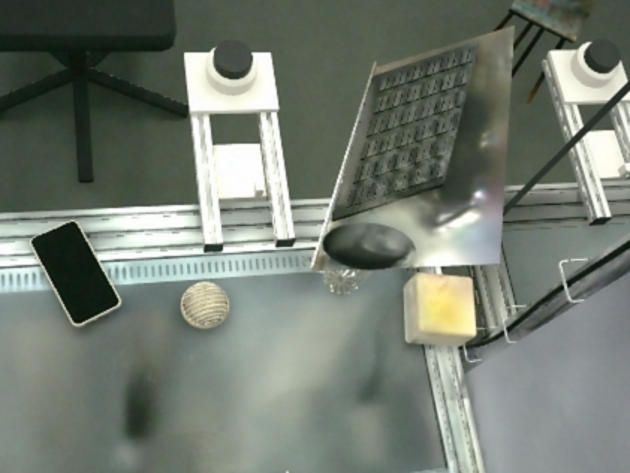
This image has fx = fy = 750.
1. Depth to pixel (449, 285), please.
47.1 inches
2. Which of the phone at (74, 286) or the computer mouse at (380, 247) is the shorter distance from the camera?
the computer mouse
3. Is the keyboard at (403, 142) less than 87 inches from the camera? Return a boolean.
true
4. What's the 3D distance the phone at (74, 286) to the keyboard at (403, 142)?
21.9 inches
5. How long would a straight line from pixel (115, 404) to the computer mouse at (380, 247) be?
19.6 inches
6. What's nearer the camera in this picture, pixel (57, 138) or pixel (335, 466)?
pixel (335, 466)
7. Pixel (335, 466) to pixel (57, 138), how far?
53.5 inches
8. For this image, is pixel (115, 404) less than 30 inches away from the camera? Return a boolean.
false
